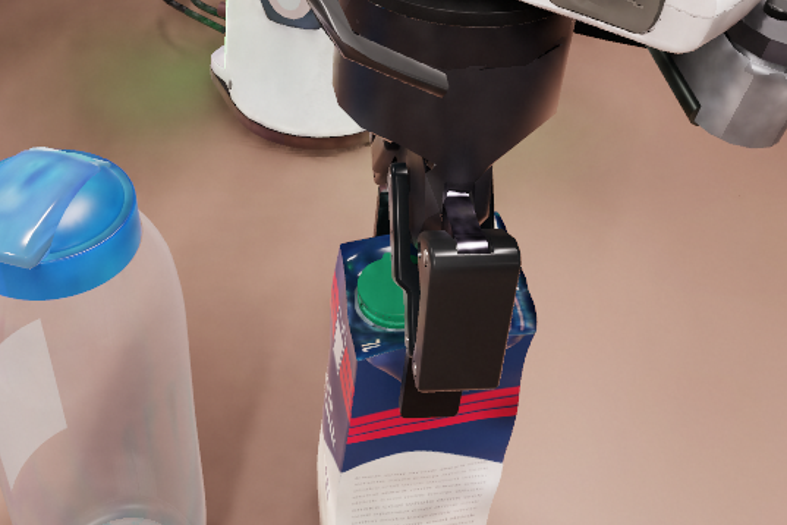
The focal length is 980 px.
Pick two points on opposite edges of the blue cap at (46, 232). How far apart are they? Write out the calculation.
True size ~ 5.5 cm
Endpoints: (32, 148), (57, 299)
Size in pixels = sqrt((57 - 32)**2 + (299 - 148)**2) = 153 px
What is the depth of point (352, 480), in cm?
42.5
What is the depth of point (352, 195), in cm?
73.4
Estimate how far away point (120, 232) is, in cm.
32.9
